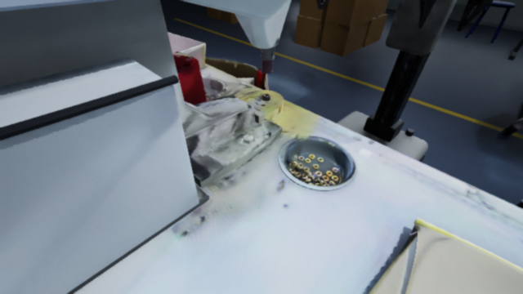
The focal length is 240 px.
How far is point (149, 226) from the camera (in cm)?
25.4
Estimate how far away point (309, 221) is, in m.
0.293
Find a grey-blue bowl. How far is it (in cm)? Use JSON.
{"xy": [317, 144], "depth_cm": 41.6}
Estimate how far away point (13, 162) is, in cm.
14.5
